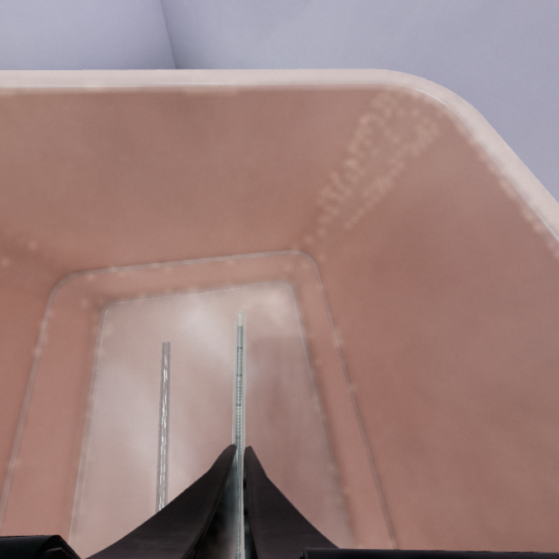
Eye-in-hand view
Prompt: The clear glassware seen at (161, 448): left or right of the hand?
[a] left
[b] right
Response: a

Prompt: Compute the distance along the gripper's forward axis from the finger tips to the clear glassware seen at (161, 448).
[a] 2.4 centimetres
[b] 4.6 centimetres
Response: a

